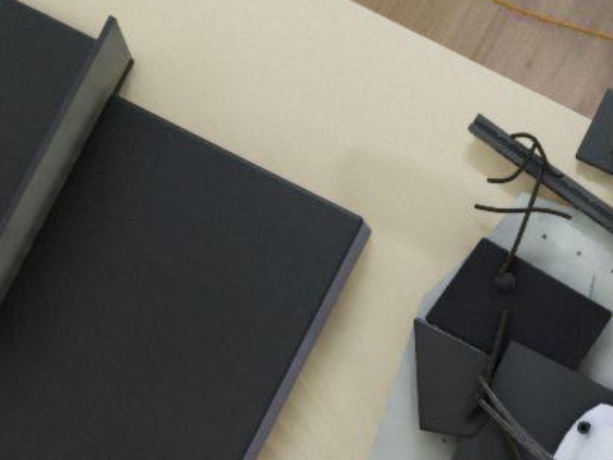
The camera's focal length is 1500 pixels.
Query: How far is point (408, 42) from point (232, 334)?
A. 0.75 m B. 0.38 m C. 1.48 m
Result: B. 0.38 m
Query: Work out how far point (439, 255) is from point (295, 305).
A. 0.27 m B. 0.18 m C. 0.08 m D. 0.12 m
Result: B. 0.18 m
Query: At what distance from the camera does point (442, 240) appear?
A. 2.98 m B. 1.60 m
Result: B. 1.60 m
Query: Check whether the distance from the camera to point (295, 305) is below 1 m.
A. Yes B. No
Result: B. No
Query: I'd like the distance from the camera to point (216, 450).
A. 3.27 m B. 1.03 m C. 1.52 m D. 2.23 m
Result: C. 1.52 m
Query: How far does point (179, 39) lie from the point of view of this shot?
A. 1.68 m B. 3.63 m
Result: A. 1.68 m
